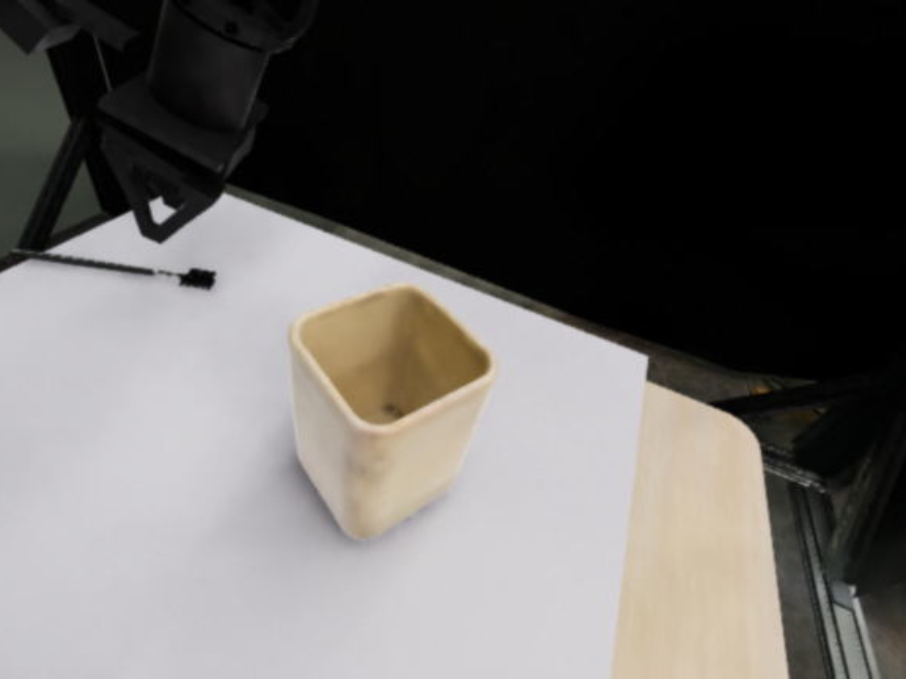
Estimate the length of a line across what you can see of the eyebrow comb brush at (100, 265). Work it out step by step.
True size ≈ 16.2 cm
Opposite edges: (9, 253), (215, 281)
Apparent size = √((215 − 9)² + (281 − 253)²) = 208 px
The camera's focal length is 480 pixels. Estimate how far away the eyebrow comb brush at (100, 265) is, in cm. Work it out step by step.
Distance = focal length × true size ÷ apparent size = 480 × 16.2 ÷ 208 = 37.4 cm
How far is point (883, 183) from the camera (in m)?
1.044
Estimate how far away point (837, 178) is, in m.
1.083
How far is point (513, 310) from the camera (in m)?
0.432
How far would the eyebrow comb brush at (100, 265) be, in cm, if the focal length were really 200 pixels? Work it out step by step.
Distance = focal length × true size ÷ apparent size = 200 × 16.2 ÷ 208 = 15.6 cm
